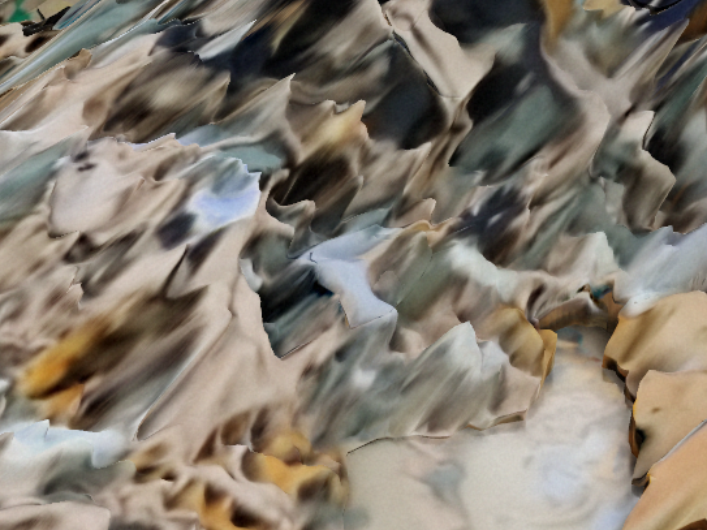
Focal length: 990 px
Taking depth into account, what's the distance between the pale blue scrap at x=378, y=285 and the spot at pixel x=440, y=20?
0.161 metres
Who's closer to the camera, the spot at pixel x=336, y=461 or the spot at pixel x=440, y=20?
The spot at pixel x=336, y=461
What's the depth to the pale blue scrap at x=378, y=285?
0.523 metres
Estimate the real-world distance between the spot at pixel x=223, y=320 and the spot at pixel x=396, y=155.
0.141 metres
